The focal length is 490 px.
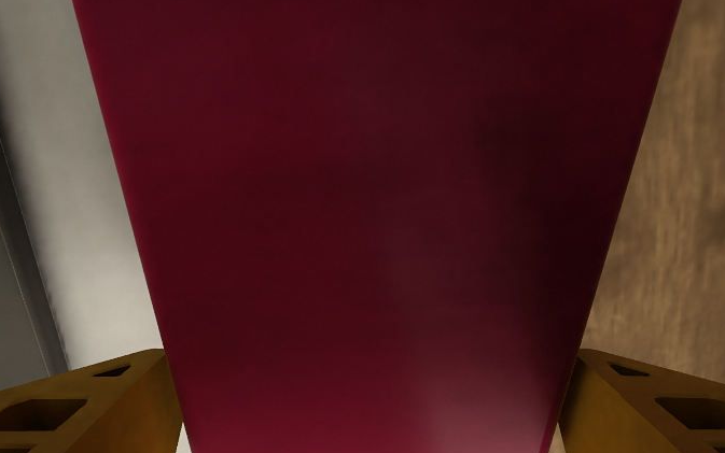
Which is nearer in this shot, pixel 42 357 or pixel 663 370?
pixel 663 370

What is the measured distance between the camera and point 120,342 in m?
0.129

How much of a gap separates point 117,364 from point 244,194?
4.2 cm

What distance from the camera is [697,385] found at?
0.244ft

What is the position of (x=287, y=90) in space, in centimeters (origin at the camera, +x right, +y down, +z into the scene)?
(-0.9, -1.6, 5.8)

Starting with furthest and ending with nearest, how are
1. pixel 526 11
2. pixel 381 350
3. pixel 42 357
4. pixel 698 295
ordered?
pixel 698 295
pixel 42 357
pixel 381 350
pixel 526 11

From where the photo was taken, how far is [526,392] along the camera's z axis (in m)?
0.084

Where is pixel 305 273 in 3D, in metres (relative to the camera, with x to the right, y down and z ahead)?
(-0.008, 0.007, 0.072)

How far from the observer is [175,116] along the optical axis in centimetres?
6.0

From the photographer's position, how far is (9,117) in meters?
0.100

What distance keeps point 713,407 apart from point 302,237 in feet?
0.210

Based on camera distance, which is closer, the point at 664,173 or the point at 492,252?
the point at 492,252

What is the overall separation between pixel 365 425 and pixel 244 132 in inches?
2.25

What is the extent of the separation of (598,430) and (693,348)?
105 mm

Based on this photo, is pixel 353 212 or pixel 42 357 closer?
pixel 353 212

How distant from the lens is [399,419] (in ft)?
0.288

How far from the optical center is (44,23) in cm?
9.1

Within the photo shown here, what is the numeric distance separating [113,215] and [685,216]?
0.147 metres

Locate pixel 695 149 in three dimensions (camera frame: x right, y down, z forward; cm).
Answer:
(8.5, -2.0, 12.5)

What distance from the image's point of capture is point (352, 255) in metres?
0.070

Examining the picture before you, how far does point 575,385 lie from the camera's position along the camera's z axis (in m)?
0.087

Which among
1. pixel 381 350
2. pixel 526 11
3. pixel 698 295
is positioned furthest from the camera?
pixel 698 295
